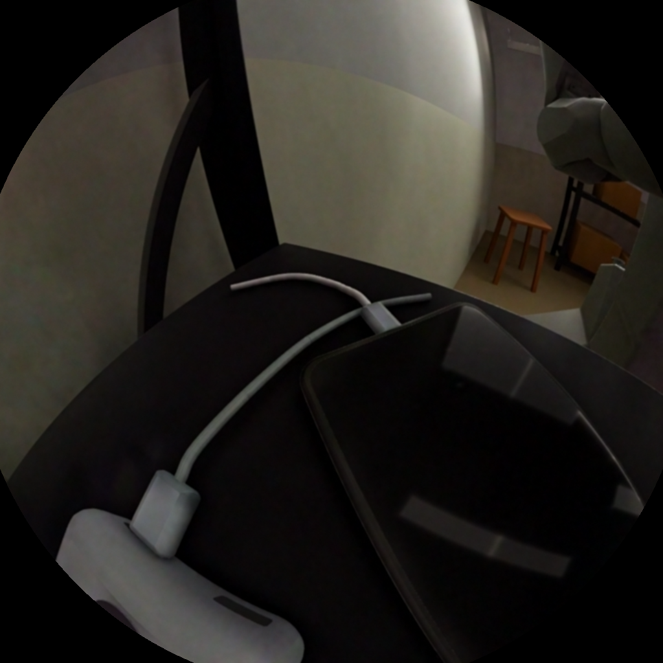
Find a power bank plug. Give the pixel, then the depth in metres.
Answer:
[171, 500], 0.041 metres

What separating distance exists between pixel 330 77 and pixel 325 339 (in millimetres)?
333

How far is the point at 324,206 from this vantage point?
294 millimetres

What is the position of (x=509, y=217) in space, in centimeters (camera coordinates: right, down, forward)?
(100.9, -64.9, 104.5)

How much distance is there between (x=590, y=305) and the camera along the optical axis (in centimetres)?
37.4

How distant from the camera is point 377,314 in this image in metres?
0.10

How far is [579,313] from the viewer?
1.411 feet

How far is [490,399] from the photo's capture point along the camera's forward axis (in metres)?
0.06

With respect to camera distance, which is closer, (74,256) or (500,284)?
(74,256)

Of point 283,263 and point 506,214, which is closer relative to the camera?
point 283,263

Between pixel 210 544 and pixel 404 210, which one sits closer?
pixel 210 544

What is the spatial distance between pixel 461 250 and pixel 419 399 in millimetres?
1371

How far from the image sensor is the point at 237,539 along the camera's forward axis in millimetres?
49

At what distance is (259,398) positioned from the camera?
3.35 inches

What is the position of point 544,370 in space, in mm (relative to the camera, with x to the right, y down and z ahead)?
(75, 14, 64)

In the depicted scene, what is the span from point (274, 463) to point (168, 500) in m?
0.03

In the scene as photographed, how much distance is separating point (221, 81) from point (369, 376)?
0.19m

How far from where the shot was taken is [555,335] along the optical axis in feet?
0.29
